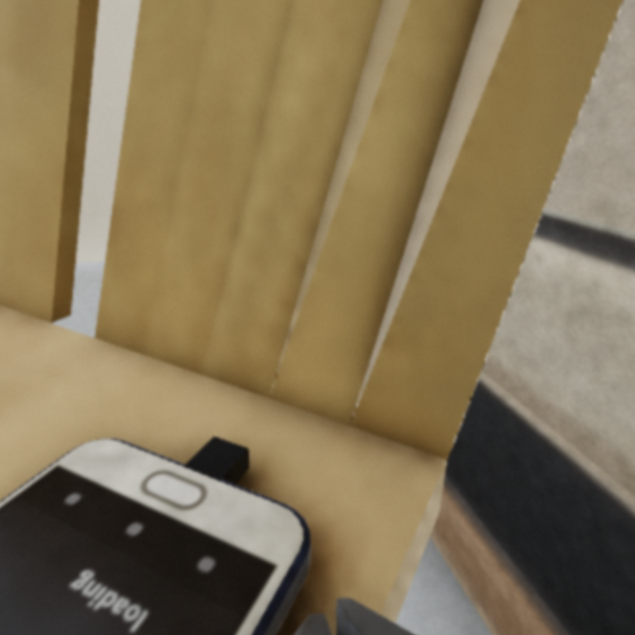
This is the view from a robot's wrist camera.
Operator: Need the closer of the spot at (447,109) and the spot at (616,424) to the camera.
Robot: the spot at (447,109)
Operator: Do you think the spot at (246,132) or the spot at (203,550) is closer to the camera?
Robot: the spot at (203,550)
Operator: What's nearer the camera in this picture, the spot at (408,447) or the spot at (170,152)?
Robot: the spot at (408,447)
Operator: How far off is the spot at (447,268) from whoever took this picture, in centimetres?
Robot: 11.7 centimeters
